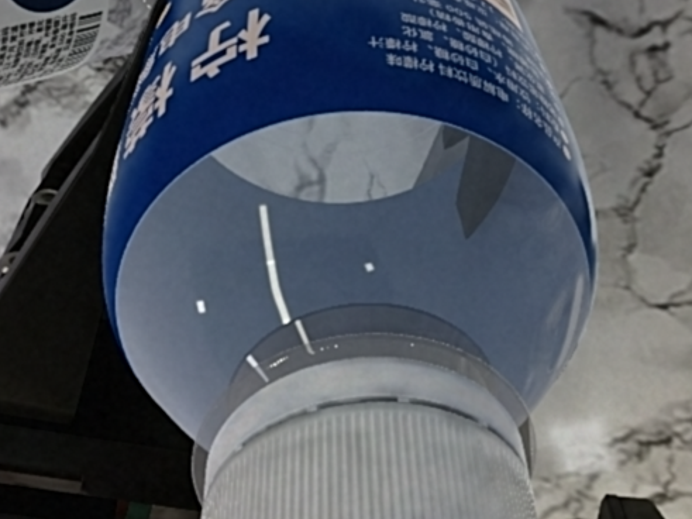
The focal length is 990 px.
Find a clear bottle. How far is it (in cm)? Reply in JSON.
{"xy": [245, 258], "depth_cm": 9.8}
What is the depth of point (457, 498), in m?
0.077
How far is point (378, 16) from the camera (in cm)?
11.3
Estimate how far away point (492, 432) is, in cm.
8.7
